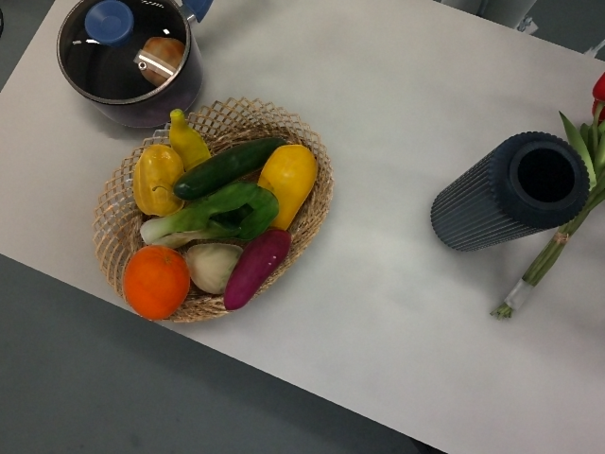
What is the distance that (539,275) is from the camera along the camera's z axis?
19.94 inches

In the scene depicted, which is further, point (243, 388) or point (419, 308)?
point (243, 388)

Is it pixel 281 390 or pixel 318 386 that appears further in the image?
pixel 281 390

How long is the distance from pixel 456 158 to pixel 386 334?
26.6 centimetres

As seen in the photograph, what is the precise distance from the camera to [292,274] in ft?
1.797

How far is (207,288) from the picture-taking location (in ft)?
1.592

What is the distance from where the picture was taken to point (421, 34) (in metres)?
0.610

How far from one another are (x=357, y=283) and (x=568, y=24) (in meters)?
1.489

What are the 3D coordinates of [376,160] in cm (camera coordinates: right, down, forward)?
(10.6, -9.5, 57.5)

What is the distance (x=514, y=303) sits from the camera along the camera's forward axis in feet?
1.685

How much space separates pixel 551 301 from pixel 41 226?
2.316 ft

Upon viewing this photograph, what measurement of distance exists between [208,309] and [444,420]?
330 mm

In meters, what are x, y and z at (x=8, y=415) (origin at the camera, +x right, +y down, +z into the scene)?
(-0.898, 0.575, 1.229)

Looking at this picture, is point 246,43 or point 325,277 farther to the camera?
point 246,43

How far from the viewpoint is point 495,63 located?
60.0 cm

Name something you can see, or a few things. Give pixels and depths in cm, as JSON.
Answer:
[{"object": "orange fruit", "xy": [168, 274], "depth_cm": 45.6}, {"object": "dark ribbed vase", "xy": [469, 217], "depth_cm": 43.9}, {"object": "green leafy bok choy", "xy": [250, 212], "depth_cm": 51.2}, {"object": "wicker basket", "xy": [313, 203], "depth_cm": 53.7}, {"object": "glass pot lid", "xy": [135, 61], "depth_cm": 49.8}]

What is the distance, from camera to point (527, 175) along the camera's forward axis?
0.461 m

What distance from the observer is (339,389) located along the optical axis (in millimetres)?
521
